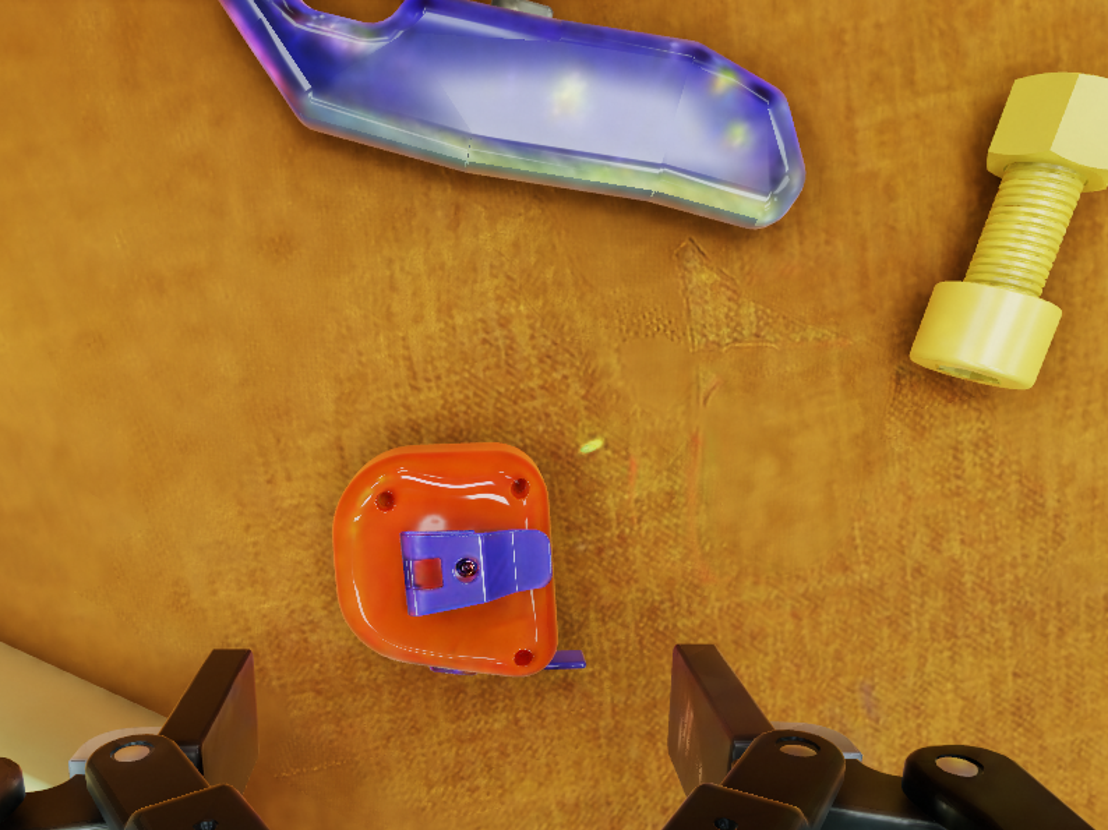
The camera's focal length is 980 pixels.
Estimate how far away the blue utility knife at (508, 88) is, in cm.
22.0
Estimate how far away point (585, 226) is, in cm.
24.3
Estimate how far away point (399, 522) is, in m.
0.224
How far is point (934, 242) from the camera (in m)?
0.243
